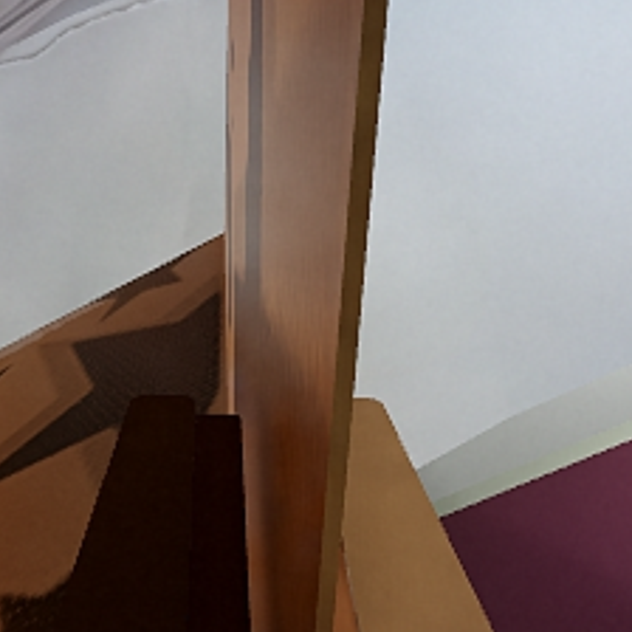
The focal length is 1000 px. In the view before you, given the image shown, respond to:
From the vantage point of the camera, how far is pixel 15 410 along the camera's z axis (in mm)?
258

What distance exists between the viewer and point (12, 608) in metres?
0.168

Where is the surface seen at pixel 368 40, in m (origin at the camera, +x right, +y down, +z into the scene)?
(0.001, -0.006, 0.022)

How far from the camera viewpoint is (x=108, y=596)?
0.151ft

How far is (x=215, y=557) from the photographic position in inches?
1.98

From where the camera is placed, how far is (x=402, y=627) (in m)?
0.046

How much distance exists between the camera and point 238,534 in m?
0.052

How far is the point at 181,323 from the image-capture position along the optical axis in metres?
0.257

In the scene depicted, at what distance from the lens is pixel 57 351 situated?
28.5cm

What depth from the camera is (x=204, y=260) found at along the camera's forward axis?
0.964ft
